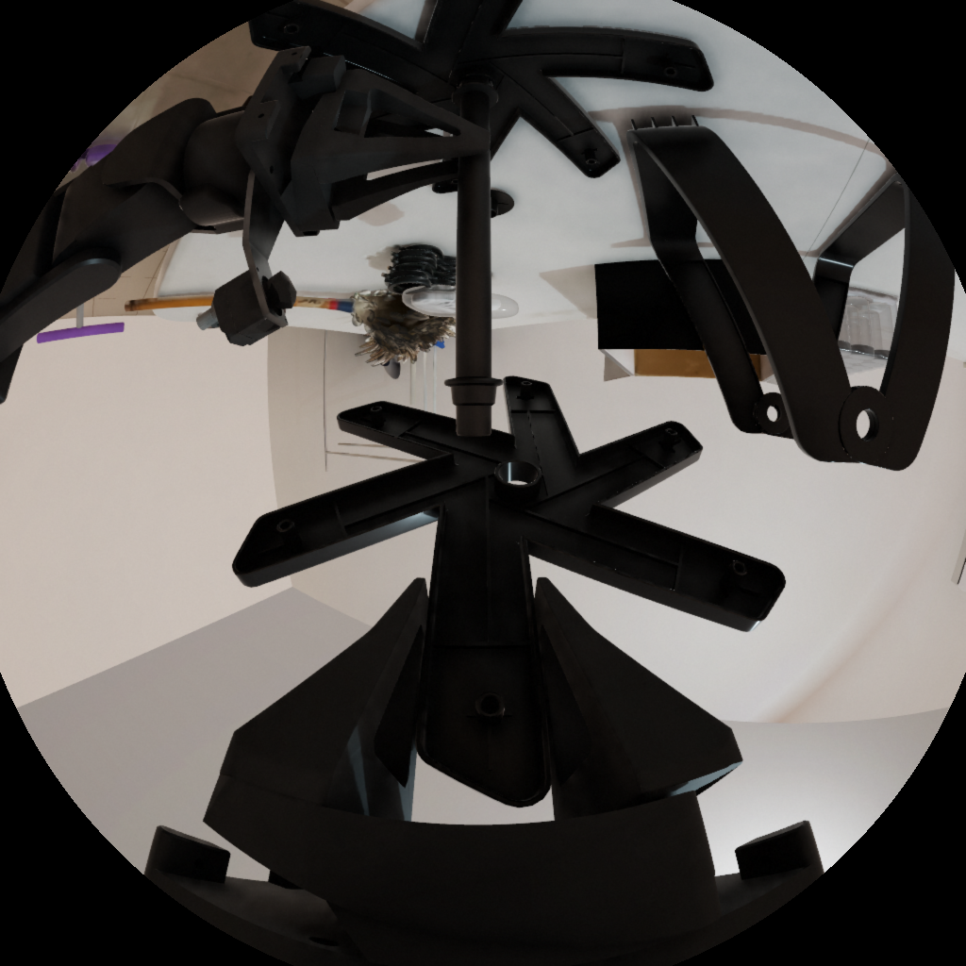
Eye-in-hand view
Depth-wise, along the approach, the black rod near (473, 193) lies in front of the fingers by 90 millimeters.
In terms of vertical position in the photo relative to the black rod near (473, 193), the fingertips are further down.
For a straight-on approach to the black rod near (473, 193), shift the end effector 3 millimeters to the left and 136 millimeters up.
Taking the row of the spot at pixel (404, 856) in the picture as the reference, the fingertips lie above it.
